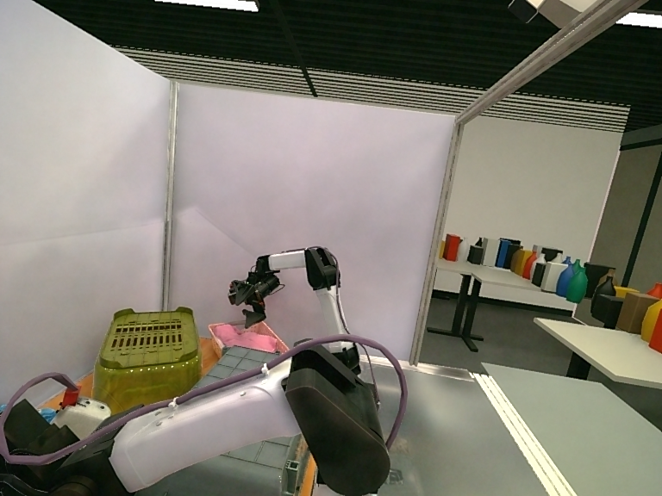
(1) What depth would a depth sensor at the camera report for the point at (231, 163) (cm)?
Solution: 123.2
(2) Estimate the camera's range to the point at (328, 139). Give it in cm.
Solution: 118.7
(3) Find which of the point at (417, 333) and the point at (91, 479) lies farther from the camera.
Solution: point at (417, 333)
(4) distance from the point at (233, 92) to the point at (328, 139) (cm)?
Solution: 39.2
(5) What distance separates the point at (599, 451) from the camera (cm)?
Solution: 97.6
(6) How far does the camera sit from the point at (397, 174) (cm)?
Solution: 118.4
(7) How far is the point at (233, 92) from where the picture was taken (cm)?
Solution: 119.0
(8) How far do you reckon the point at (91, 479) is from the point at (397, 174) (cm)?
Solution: 111.0
